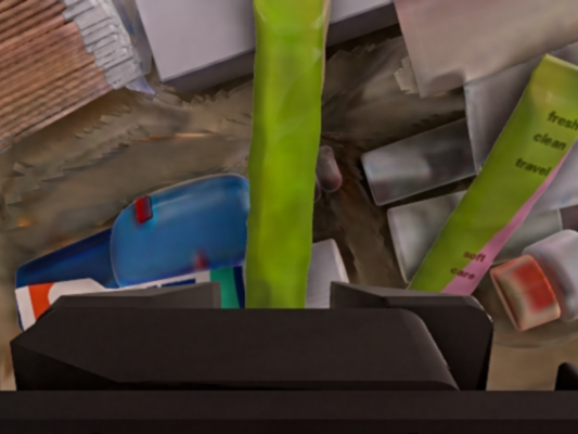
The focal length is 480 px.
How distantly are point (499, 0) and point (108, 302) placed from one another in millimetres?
149

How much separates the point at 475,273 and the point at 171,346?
5.53 inches

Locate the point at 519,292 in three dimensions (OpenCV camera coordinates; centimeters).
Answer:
(8.2, 2.7, 17.2)

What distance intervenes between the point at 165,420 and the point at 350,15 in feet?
0.478

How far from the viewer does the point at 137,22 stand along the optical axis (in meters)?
0.191

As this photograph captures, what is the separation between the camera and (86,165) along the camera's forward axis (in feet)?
0.653

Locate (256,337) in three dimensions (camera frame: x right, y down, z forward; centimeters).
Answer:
(-0.5, 2.0, 8.1)

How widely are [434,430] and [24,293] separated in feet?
0.702

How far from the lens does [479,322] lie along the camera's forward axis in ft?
0.291

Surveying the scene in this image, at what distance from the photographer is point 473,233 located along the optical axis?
0.580 ft

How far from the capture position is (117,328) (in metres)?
0.082

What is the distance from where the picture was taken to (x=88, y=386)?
0.076 metres

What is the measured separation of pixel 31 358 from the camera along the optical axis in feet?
0.254

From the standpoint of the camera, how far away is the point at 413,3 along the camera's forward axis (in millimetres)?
163

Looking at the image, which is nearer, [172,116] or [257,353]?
[257,353]

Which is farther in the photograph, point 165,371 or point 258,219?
point 258,219

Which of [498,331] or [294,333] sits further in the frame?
[498,331]
